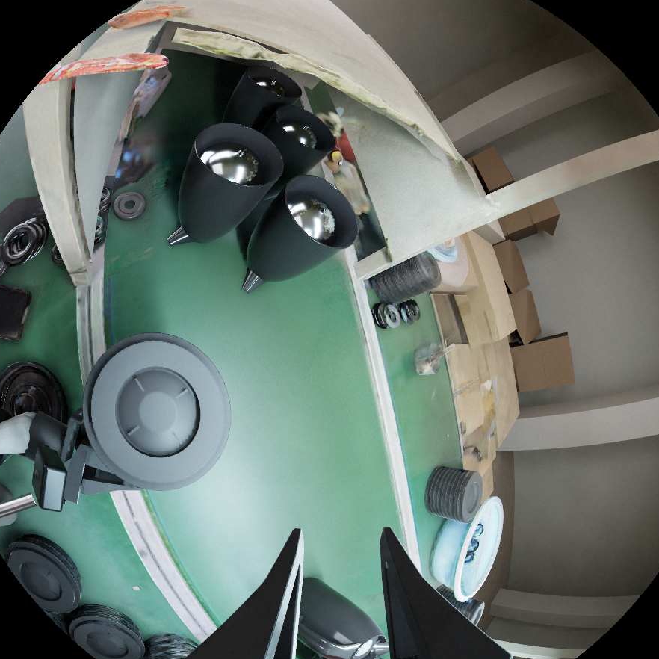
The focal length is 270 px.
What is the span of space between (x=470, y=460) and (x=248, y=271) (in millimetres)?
1200

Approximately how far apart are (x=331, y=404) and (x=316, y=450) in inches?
3.77

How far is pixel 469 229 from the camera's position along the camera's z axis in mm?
435

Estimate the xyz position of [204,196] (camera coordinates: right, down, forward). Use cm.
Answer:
(-15.8, -17.0, 29.3)

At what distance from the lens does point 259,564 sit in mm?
335

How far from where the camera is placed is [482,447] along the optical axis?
44.72 inches

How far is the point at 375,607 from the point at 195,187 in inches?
37.44

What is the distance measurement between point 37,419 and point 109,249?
10.92 inches

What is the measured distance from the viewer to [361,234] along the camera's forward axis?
2.325 feet

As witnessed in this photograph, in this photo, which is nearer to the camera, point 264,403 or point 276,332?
point 264,403

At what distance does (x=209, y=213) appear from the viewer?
1.056 ft

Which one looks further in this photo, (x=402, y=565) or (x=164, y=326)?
(x=164, y=326)

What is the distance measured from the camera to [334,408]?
52.0 cm

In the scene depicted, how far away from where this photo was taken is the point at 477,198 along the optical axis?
1.250 ft

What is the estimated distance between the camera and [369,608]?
0.422 meters

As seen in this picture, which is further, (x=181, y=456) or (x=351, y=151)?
(x=351, y=151)

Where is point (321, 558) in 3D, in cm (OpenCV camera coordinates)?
(-1.9, 45.2, 40.5)
